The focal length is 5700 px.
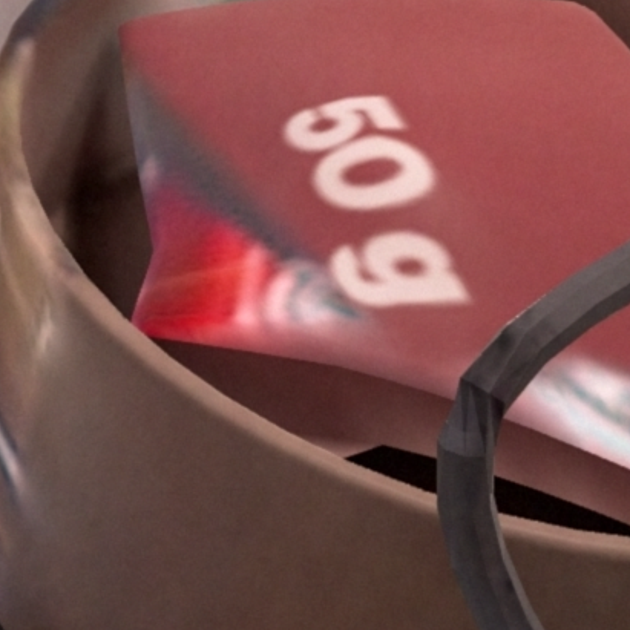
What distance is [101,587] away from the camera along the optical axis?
658mm

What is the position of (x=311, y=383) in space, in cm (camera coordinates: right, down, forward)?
(0.0, 0.8, 64.9)

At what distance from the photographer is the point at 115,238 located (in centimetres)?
71.2

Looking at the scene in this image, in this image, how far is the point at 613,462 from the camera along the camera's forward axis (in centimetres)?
65.2

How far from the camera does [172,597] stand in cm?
65.0

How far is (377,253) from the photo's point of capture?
64.9 cm

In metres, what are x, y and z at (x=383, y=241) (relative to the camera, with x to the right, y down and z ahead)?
(0.008, -0.008, 0.649)

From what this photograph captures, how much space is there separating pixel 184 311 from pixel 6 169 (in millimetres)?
31

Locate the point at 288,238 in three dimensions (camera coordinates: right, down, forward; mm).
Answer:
(-3, -9, 652)

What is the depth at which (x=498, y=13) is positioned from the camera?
0.71 m

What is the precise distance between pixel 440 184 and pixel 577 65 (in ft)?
0.16

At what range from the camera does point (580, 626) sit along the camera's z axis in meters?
0.63

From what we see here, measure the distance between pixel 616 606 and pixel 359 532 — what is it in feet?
0.10

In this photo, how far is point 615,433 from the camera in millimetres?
651

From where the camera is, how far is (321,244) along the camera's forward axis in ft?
2.13
